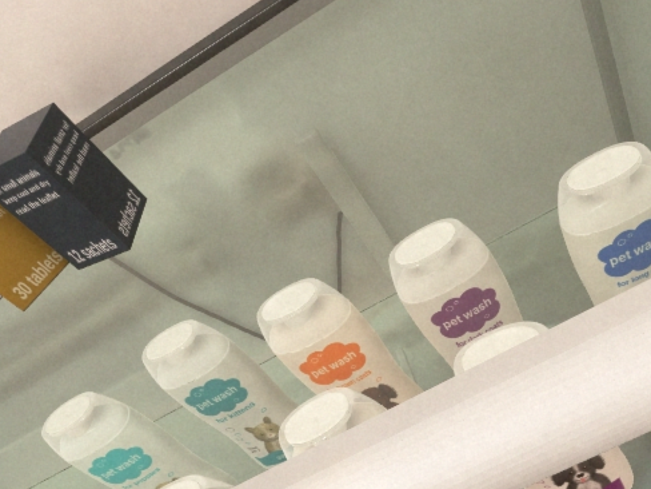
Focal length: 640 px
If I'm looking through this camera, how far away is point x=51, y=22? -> 654mm.
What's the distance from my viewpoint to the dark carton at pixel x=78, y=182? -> 472mm.
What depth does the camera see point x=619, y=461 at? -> 444mm.
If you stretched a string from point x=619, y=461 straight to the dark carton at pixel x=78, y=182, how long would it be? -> 431mm.
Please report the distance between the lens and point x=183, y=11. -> 676mm.
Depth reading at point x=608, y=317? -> 260mm.
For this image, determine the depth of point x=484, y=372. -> 272mm.
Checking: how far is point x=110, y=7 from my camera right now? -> 657mm.
